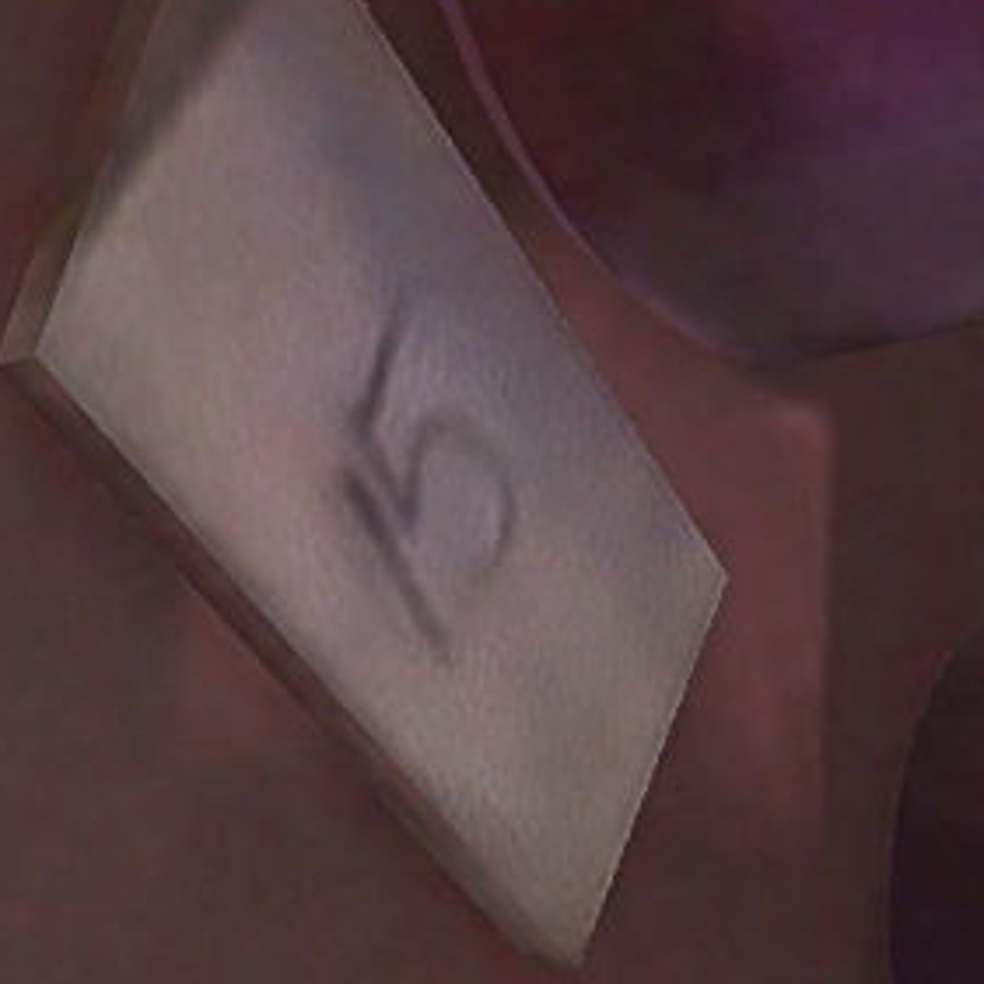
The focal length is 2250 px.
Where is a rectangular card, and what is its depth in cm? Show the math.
Location: (548, 565)
Opposite edges: (102, 63), (614, 871)
Span in the image = √((614 - 102)² + (871 - 63)²) = 957 px
True span ≈ 10.9 cm
Distance from the camera = focal length × true span / span in the image = 2250 × 10.9 / 957 = 25.6 cm
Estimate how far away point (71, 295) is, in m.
0.21
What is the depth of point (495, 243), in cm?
25.9
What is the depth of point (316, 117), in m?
0.24
